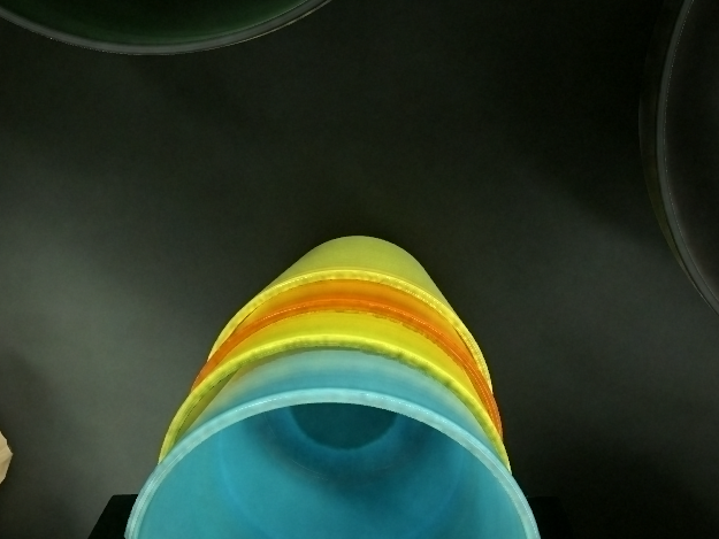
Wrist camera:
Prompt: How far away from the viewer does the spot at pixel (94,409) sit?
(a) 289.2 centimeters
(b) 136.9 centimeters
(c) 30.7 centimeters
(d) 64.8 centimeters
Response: c

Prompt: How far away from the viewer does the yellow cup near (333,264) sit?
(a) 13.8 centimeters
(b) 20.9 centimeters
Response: b

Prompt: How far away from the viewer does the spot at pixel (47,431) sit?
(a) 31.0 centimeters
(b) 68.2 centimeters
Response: a

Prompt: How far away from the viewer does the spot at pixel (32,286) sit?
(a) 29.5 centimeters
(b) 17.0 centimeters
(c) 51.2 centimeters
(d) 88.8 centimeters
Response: a

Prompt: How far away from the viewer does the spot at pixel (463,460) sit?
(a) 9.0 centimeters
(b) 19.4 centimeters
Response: b

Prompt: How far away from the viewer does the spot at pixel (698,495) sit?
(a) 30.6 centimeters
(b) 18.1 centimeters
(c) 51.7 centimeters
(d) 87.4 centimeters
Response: a

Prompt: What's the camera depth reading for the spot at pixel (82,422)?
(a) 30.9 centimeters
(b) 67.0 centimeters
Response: a

